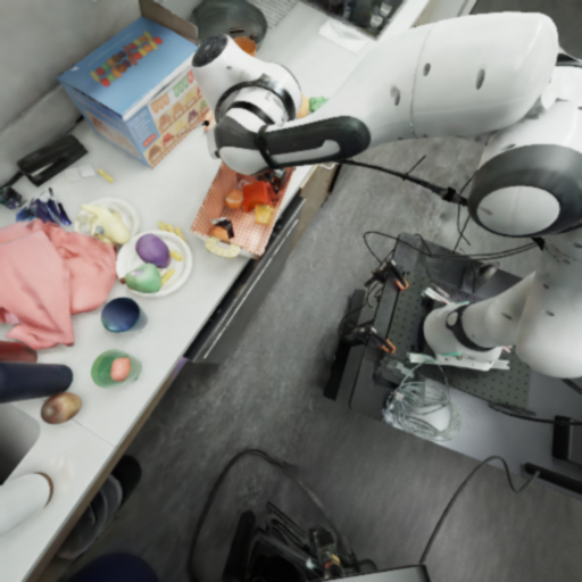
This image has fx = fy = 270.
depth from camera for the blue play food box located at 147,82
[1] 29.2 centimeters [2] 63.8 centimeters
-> [2] 63.8 centimeters
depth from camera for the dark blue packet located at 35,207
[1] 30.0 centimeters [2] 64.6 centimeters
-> [2] 64.6 centimeters
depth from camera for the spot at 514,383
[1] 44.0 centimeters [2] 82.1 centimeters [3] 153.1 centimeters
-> [2] 82.1 centimeters
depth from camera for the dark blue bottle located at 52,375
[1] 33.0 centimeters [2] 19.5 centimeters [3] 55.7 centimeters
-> [3] 55.7 centimeters
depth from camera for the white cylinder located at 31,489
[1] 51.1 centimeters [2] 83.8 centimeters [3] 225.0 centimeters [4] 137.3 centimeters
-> [1] 51.1 centimeters
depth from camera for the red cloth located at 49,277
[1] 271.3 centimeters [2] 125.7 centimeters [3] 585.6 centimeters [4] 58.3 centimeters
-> [4] 58.3 centimeters
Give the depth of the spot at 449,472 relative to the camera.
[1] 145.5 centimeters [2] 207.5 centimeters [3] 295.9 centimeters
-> [1] 145.5 centimeters
